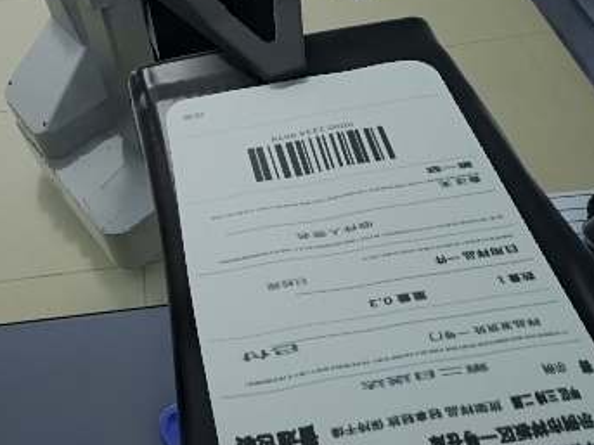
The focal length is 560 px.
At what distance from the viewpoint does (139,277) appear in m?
1.405

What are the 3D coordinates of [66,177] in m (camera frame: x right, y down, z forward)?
(-0.556, -0.104, 1.257)

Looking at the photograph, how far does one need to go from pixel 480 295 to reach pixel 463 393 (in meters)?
0.027

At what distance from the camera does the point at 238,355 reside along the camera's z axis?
0.514ft

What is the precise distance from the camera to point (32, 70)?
1.211 metres

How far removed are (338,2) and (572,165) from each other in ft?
2.825

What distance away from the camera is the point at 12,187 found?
1499 mm

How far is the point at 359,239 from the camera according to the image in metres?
0.177

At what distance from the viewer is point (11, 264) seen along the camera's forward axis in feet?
4.558

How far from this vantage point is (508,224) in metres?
0.185

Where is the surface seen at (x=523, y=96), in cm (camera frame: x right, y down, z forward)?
(61.9, -37.8, 176.9)

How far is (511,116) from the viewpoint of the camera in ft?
5.672

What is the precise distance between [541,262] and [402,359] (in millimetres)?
50

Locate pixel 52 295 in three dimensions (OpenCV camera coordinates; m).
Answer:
(-0.627, 0.190, 1.362)

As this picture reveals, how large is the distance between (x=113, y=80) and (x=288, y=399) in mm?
1062

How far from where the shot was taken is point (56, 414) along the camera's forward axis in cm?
23.7

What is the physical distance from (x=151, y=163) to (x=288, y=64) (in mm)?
61

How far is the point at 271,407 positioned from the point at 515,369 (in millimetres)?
62
